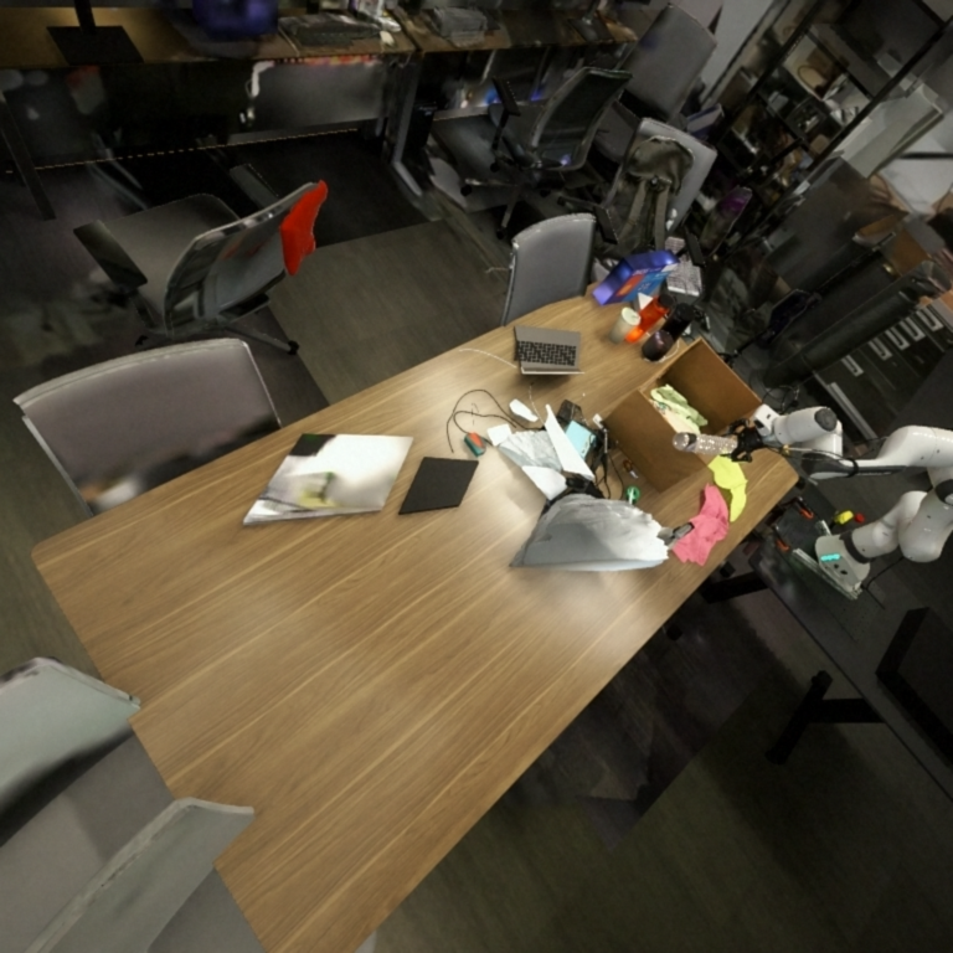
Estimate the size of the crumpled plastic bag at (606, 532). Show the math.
Real size ≈ 39.1 cm
Opposite edges: (531, 532), (658, 532)
Size in pixels = 658 - 531 = 127 px
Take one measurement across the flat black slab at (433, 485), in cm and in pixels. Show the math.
Real size ≈ 17.1 cm
Opposite edges: (414, 476), (462, 498)
Size in pixels = sqrt((462 - 414)^2 + (498 - 476)^2) = 53 px
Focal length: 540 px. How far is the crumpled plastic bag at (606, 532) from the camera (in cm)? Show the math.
Distance = focal length * real size / size in pixels = 540 * 39.1 / 127 = 166.3 cm
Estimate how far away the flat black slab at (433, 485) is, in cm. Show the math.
Distance = focal length * real size / size in pixels = 540 * 17.1 / 53 = 174.2 cm
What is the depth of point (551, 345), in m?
2.149
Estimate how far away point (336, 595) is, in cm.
152.0
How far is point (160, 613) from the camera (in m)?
1.363
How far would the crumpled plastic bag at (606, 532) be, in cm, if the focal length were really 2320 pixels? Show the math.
Distance = focal length * real size / size in pixels = 2320 * 39.1 / 127 = 714.3 cm
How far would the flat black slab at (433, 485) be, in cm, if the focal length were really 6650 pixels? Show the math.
Distance = focal length * real size / size in pixels = 6650 * 17.1 / 53 = 2145.6 cm
